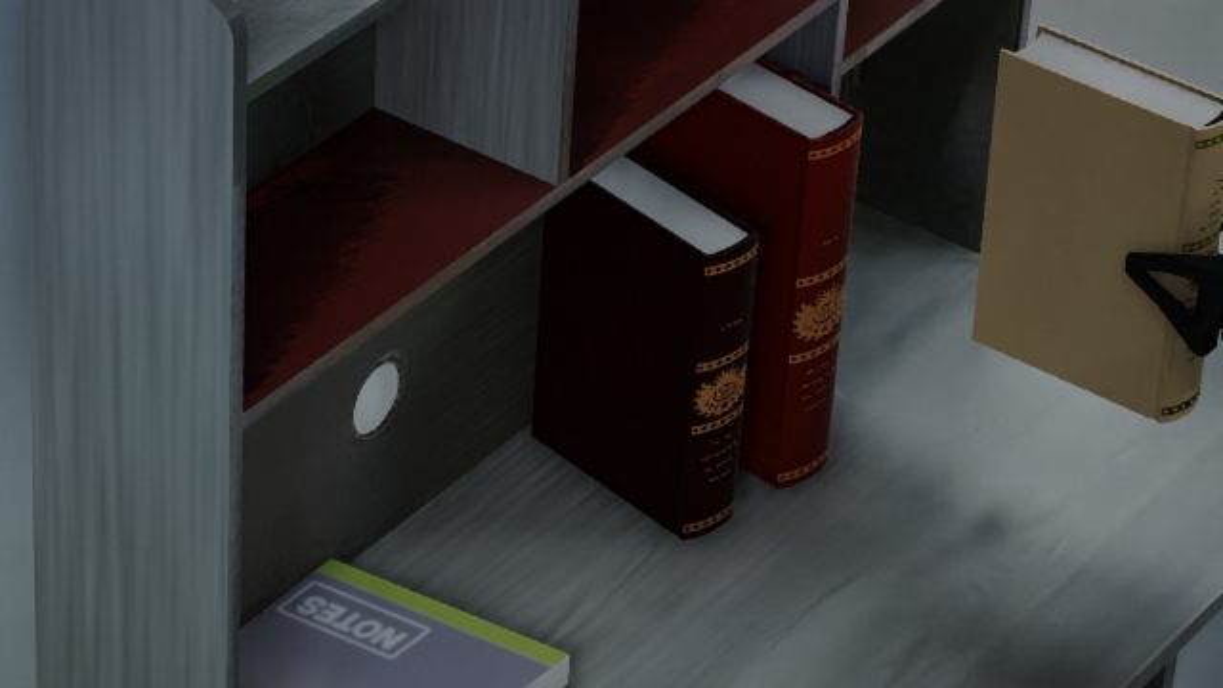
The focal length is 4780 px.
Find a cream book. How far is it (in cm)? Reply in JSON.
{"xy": [1139, 169], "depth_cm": 304.7}
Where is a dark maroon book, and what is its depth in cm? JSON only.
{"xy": [633, 245], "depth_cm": 307.5}
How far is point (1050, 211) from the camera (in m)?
3.110
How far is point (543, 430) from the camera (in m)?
3.225
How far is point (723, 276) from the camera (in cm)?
303.8
